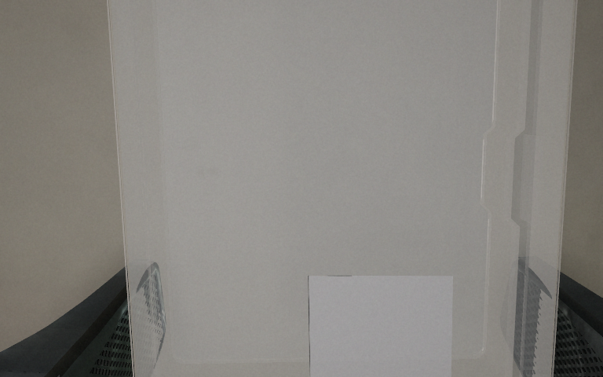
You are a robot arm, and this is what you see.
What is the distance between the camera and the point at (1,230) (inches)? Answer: Estimated at 6.2 inches.
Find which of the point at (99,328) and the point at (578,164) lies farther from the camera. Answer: That would be the point at (578,164).
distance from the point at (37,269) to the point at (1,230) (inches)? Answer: About 0.6 inches.
